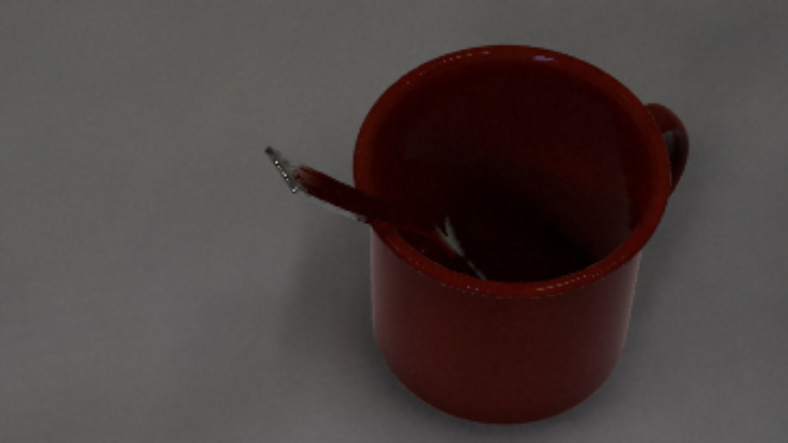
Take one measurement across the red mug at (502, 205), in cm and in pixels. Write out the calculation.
Real size ≈ 11.3 cm
Opposite edges: (433, 408), (556, 51)
Size in the image = √((556 - 433)² + (408 - 51)²) = 378 px
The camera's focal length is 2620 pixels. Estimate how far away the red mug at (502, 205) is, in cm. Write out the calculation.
Distance = focal length × real size / size in the image = 2620 × 11.3 / 378 = 78.3 cm
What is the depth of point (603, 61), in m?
0.885
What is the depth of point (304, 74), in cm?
87.7
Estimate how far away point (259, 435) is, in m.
0.795
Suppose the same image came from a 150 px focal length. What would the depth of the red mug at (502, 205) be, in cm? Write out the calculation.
Distance = focal length × real size / size in the image = 150 × 11.3 / 378 = 4.5 cm
